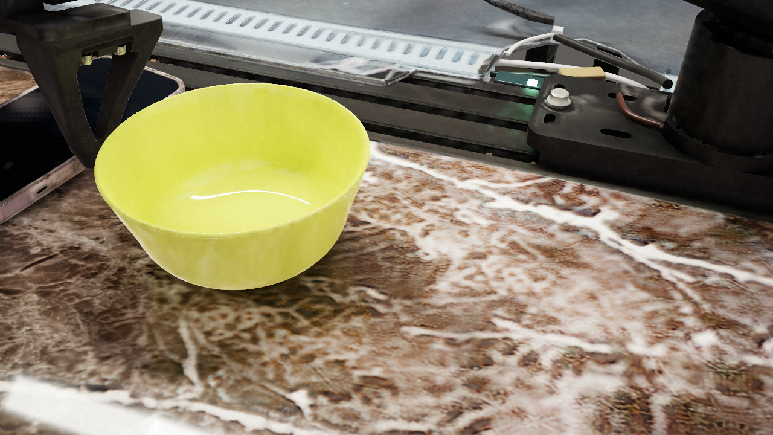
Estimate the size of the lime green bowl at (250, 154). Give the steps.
Real size ~ 10.6 cm
Opposite edges: (97, 186), (359, 186)
Apparent size = 359 - 97 = 262 px
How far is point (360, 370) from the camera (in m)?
0.286
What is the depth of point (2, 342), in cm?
29.4
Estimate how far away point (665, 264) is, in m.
0.336
